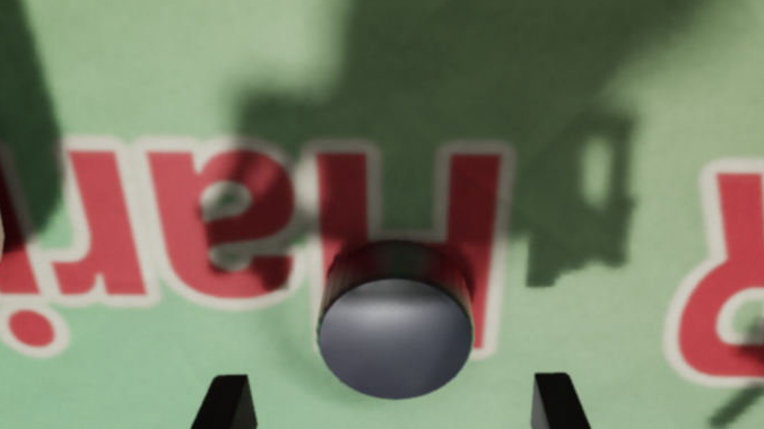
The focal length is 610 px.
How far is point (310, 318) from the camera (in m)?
0.171
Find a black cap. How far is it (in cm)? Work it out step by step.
Location: (366, 326)
Edges: (394, 239), (394, 399)
Size in pixels = 399 - 239 = 160 px
Physical size: about 4.3 cm
Distance = focal length * physical size / size in pixels = 610 * 4.3 / 160 = 16.4 cm
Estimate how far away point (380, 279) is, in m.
0.145
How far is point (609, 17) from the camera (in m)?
0.133
